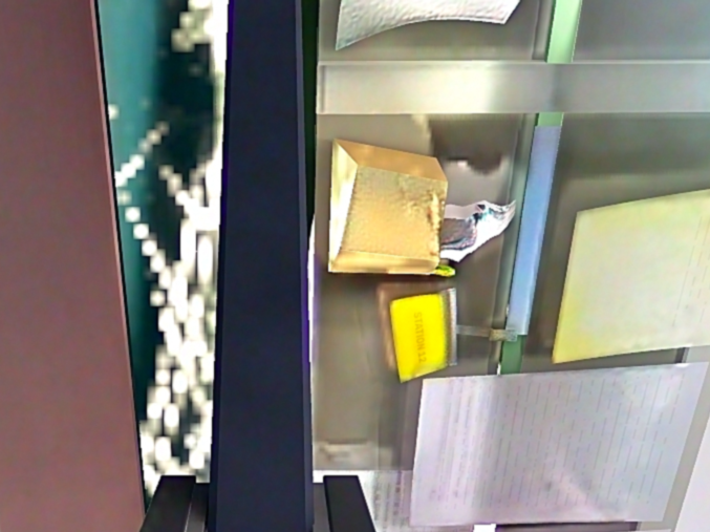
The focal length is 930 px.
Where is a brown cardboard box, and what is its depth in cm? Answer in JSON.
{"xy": [401, 218], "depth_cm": 81.6}
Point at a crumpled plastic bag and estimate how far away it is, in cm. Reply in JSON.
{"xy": [459, 242], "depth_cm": 84.4}
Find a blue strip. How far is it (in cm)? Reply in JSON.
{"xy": [534, 200], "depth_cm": 86.0}
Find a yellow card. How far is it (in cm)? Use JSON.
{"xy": [432, 333], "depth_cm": 93.3}
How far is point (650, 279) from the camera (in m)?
0.897
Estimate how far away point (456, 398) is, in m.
0.966
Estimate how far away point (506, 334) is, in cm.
93.2
